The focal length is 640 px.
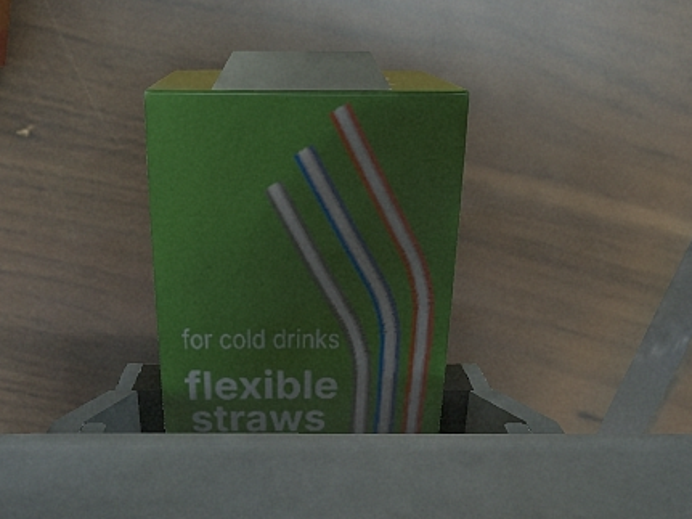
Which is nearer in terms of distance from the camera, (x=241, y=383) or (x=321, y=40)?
(x=241, y=383)

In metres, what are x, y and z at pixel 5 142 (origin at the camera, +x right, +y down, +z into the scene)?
(-0.115, -0.040, 0.205)

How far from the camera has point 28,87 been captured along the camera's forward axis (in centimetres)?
20.0

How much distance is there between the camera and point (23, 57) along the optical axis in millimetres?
197

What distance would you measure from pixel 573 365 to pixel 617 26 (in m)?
0.123

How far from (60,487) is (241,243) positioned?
6.7 cm

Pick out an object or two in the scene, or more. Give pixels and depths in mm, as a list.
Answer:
- green box [310,257]: 158 mm

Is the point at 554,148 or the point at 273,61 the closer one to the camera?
the point at 273,61

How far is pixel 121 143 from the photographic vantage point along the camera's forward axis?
0.209m

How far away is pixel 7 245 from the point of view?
218 mm

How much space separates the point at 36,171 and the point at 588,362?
216 millimetres

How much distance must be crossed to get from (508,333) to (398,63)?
109 millimetres

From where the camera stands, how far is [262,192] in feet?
0.496

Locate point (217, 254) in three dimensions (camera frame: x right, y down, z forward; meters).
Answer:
(-0.032, -0.001, 0.156)

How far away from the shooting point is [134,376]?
0.176m

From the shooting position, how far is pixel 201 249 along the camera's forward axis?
0.155 m

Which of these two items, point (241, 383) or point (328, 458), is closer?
point (328, 458)

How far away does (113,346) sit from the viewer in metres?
0.235
